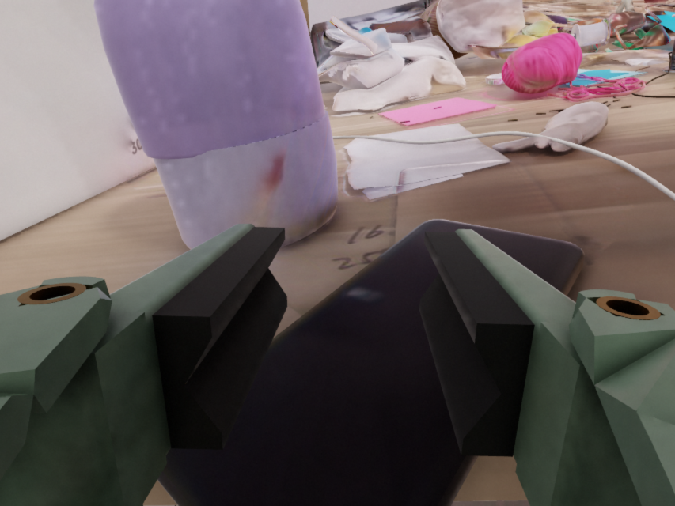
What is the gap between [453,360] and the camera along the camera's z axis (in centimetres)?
7.1

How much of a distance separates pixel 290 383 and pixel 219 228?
0.12 m

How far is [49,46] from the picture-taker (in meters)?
0.36

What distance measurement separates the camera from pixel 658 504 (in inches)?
0.85

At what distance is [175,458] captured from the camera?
0.11m

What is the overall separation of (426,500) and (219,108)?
0.17m

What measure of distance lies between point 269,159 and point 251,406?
123mm

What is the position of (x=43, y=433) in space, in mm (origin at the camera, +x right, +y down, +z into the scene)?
(-31, 19, 45)

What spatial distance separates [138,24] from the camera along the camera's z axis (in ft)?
0.58

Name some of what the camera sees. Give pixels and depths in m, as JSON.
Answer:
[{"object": "white plastic bags", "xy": [375, 69], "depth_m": 0.588}, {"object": "white glove", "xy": [578, 118], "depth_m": 0.304}, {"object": "pink yarn ball", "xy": [531, 61], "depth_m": 0.458}, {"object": "white folded sheet", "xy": [436, 165], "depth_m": 0.304}, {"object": "colourful craft materials", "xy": [637, 22], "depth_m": 0.683}, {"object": "pink paper sheet", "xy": [429, 110], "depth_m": 0.504}]

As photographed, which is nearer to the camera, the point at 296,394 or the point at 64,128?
the point at 296,394

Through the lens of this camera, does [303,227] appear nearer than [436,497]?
No

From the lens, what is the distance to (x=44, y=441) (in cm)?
4.5

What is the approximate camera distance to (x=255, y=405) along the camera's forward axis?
0.12m

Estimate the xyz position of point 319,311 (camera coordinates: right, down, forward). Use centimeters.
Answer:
(-0.7, 2.3, 15.9)

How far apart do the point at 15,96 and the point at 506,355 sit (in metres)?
0.42

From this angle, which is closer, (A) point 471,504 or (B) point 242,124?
(B) point 242,124

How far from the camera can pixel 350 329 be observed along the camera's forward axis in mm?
147
